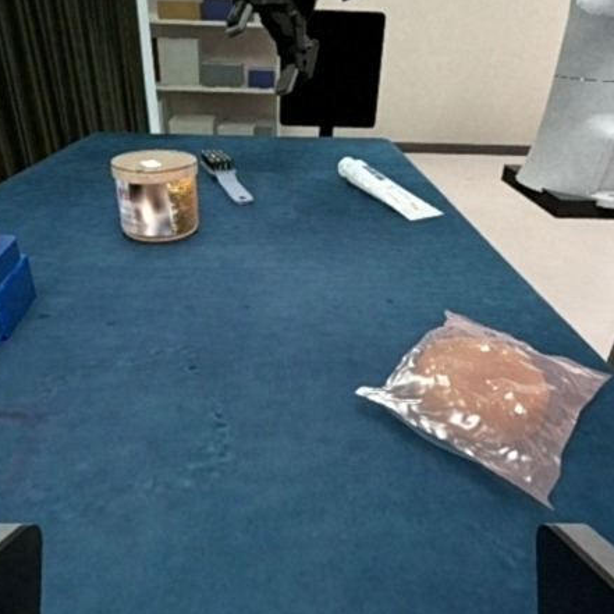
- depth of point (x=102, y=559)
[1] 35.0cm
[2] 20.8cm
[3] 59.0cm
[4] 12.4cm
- [2] 20.8cm
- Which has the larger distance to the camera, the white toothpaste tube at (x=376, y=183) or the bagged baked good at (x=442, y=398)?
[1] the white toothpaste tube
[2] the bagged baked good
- [1] the white toothpaste tube
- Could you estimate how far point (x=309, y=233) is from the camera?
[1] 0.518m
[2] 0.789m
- [1] 0.518m
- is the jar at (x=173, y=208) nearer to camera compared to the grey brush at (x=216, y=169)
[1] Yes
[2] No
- [1] Yes
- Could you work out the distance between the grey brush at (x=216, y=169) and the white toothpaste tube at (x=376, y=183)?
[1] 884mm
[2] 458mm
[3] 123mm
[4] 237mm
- [4] 237mm
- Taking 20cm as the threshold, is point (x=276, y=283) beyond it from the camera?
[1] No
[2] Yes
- [2] Yes
